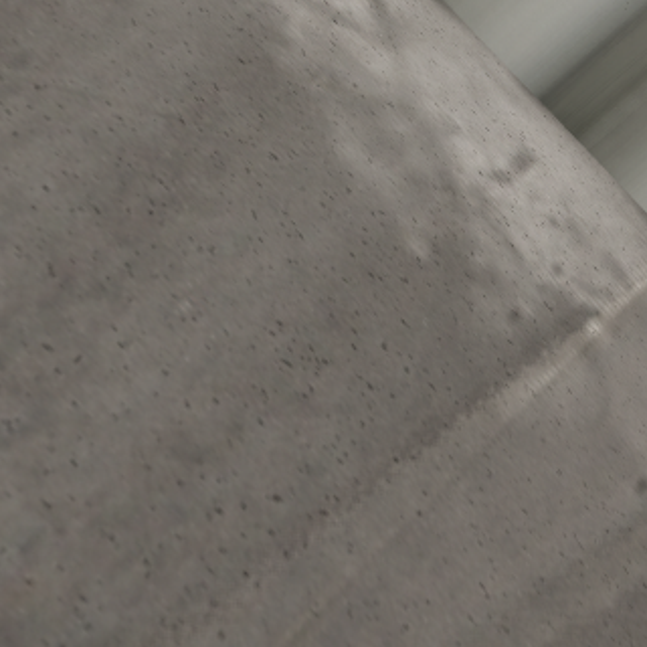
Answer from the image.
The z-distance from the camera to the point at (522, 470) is 52.7 centimeters.
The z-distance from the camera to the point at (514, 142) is 74.4 centimeters.
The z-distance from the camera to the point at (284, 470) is 42.4 centimeters.
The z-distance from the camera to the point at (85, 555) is 35.0 centimeters.
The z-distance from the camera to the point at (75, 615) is 33.7 centimeters.
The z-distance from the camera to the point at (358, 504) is 44.0 centimeters.
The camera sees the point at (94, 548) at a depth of 35.3 centimeters.
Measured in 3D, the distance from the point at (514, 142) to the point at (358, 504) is 35.5 centimeters.
